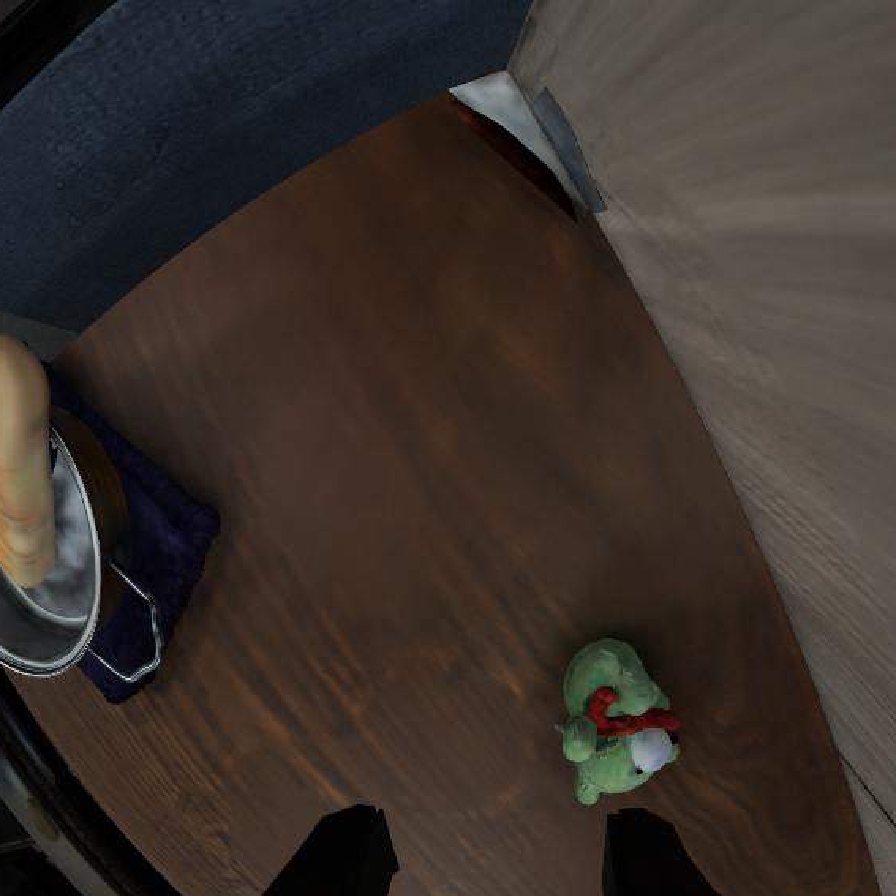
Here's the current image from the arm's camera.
Input: Please estimate how far point (x=82, y=618) lies ahead of the gripper tips along its pointing axis. Roughly is fine.
Output: 6 cm
Input: In the direction the gripper is pointing, how far off is the baguette? Roughly is fine.
Output: 3 cm
Input: how should the end effector move to reach point (x=329, y=359), relative to itself
Roughly is fine.
Output: left 6 cm, up 10 cm, forward 10 cm
Input: find the forward offset of the green plush toy from the fingertips along the approach axis
Roughly is fine.
Output: 7 cm
Input: The distance from the gripper fingertips to point (x=402, y=738) is what? Roughly is fine.
Output: 11 cm
Input: By how much, and which way, is the baguette off to the side of the gripper? Roughly is fine.
Output: left 15 cm
Input: Sideways move to line up with the green plush toy, please. Roughly is fine.
Output: right 4 cm
Input: The baguette relative to the end effector axis, up/down, as seen from the wrist camera? Roughly is fine.
Output: up 7 cm
